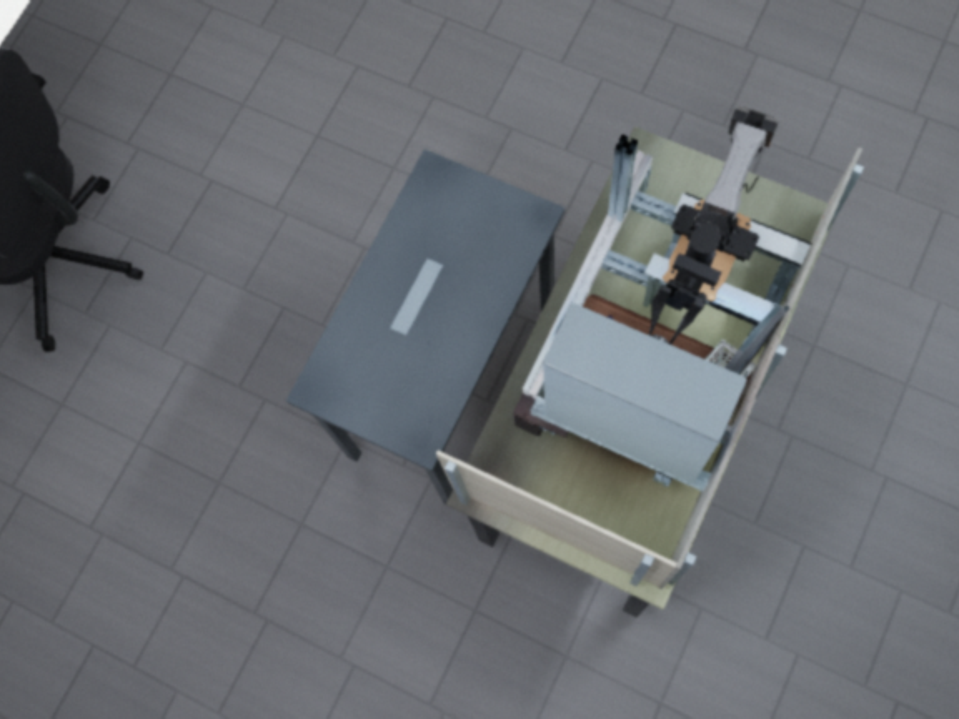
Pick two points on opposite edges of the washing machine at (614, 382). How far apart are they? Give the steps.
Actual size ≈ 37.5 cm
Edge pixels: (547, 352), (724, 433)
Size in pixels = sqrt((724 - 547)^2 + (433 - 352)^2) = 195 px
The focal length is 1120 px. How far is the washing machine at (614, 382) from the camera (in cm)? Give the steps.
Depth = focal length * actual size / size in pixels = 1120 * 37.5 / 195 = 215.4 cm
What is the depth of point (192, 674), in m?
3.41
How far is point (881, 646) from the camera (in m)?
3.29
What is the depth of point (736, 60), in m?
3.90
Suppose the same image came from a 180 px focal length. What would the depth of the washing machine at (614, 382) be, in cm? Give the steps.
Depth = focal length * actual size / size in pixels = 180 * 37.5 / 195 = 34.6 cm
